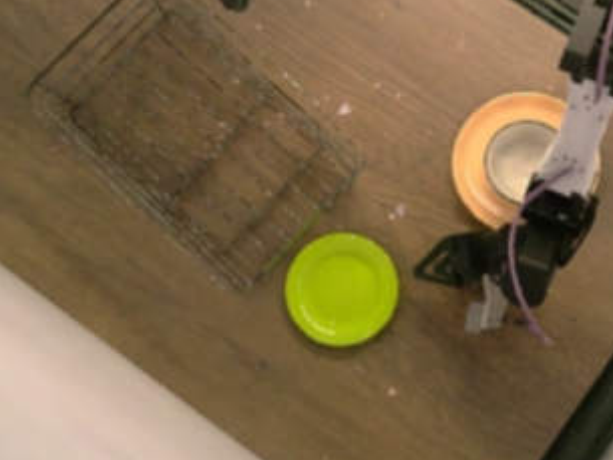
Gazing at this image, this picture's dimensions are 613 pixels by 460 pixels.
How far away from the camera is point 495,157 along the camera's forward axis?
1487 mm

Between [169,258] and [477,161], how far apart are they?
44.4 cm

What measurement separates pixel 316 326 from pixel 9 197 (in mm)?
476

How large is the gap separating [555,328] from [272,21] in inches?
23.22

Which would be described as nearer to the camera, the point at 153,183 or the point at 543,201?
the point at 543,201

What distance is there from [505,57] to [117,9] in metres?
0.56

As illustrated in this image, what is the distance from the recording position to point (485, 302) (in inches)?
55.15

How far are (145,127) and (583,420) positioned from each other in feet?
2.39

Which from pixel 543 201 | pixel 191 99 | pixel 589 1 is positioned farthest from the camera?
pixel 191 99

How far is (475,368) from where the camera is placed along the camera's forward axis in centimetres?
147.0

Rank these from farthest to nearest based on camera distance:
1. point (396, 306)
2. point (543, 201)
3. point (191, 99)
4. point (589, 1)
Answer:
point (191, 99) > point (396, 306) > point (543, 201) > point (589, 1)

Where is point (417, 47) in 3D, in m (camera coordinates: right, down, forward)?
(0.155, -0.258, 1.559)

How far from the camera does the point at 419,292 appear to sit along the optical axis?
1.50 m

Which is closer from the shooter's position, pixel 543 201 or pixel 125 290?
pixel 543 201

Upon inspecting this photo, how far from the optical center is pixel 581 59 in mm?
1124

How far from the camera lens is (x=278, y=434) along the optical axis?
150.0 centimetres

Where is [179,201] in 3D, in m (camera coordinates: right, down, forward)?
(-0.174, -0.039, 1.576)

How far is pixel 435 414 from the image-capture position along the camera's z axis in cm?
146.9

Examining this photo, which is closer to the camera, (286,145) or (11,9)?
(286,145)

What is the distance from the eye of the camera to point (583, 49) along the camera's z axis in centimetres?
112.5

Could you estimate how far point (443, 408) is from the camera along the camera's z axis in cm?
146.8

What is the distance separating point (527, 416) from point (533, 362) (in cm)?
7.2

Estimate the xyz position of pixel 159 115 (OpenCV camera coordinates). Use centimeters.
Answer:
(-20.5, -16.2, 160.3)
